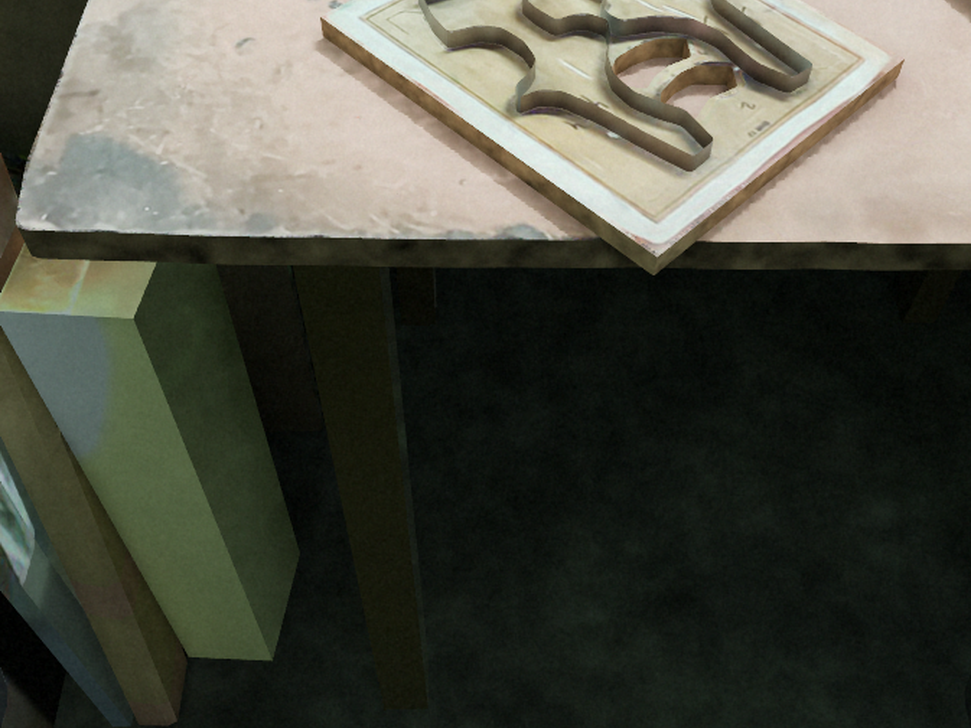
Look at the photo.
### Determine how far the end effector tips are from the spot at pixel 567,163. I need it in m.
0.444 metres

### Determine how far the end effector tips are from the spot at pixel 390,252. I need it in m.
0.428 metres

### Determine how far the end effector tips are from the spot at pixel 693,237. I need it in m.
0.426 metres

